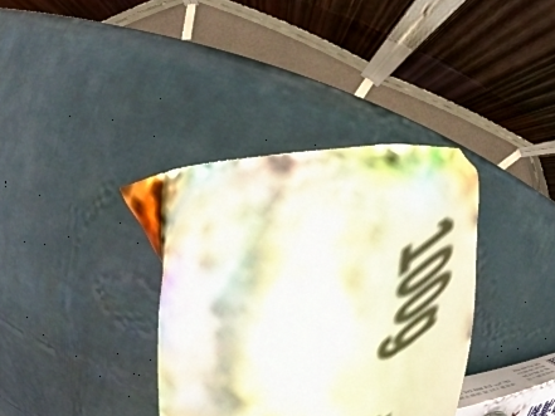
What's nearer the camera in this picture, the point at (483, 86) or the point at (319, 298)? the point at (319, 298)
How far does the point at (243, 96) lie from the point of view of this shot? approx. 18.7 cm
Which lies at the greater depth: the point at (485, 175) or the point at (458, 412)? the point at (485, 175)
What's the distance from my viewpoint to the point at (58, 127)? approx. 18.6 cm
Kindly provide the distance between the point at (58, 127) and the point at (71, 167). approx. 3.1 cm
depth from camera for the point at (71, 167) approx. 18.7 cm
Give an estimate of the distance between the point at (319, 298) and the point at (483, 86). approx. 84.4 cm
